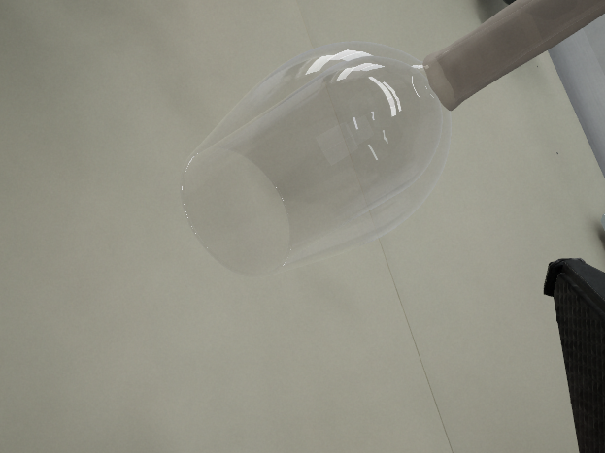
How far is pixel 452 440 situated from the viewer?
0.319 metres

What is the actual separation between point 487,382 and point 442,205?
0.337 feet

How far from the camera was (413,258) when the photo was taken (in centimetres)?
35.8

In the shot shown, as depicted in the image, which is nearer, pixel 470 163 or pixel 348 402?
pixel 348 402

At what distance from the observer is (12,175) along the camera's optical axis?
0.212 metres

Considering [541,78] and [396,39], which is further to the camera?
[541,78]

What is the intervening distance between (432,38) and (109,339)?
1.183 feet

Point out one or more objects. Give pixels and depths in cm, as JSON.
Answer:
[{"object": "clear wine glass", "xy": [335, 145], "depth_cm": 21.1}]

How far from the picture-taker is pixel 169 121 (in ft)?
0.888

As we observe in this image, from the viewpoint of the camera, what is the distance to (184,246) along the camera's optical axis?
0.250 m

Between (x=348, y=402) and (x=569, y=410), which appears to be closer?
(x=348, y=402)

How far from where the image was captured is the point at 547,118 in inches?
23.97

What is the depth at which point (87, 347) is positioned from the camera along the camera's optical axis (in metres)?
0.207

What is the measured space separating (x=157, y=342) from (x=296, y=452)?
0.066 metres

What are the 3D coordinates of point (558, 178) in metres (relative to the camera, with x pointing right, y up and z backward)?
(0.206, 0.038, -0.567)

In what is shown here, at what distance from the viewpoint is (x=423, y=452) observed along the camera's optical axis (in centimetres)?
30.1

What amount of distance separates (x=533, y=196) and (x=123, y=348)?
0.375 metres

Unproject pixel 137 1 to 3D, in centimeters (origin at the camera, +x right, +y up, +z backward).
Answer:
(-6.7, 9.1, -28.6)
